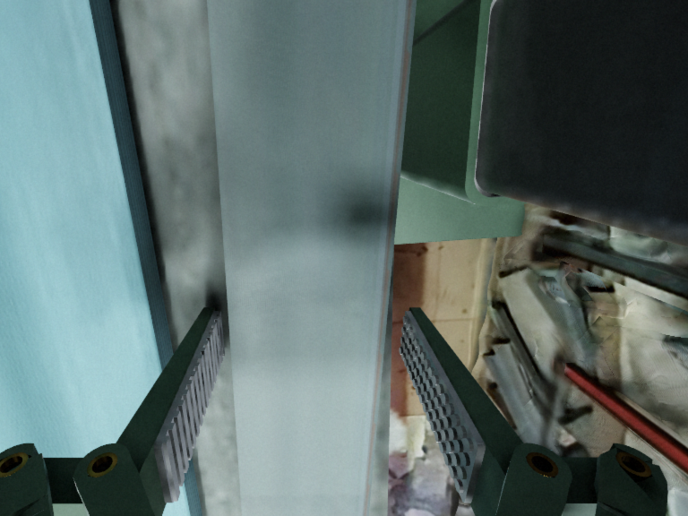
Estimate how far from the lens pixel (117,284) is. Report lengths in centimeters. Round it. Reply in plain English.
In this image, the depth of pixel (117,284) is roughly 12 cm.
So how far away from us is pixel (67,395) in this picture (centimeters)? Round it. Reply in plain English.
From the viewpoint of this photo, pixel (67,395) is 12 cm away.
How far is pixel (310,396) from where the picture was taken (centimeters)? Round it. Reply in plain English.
The camera is separated from pixel (310,396) by 16 cm.
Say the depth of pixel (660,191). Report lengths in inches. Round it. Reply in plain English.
The distance between the lens and pixel (660,191) is 6 in.
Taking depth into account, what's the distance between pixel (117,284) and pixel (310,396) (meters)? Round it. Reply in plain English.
The straight-line distance between pixel (117,284) and pixel (310,396) is 0.09 m.
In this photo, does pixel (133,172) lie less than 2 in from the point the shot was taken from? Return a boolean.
false
